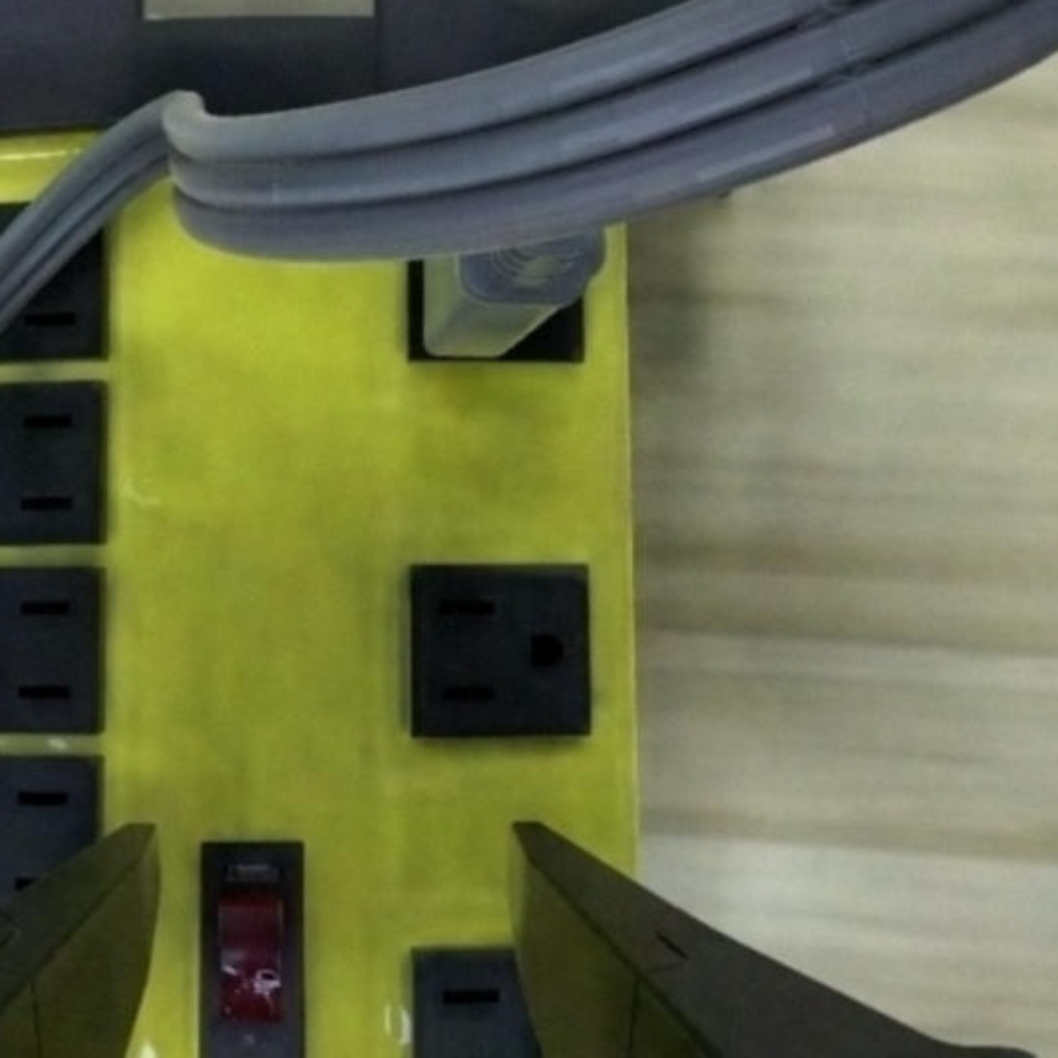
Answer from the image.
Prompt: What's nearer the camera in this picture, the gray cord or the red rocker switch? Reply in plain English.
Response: In the comparison between the gray cord and the red rocker switch, the closer to the camera is the gray cord.

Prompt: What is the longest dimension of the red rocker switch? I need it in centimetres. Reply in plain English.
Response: The real-world length of the red rocker switch comes to approximately 1.8cm.

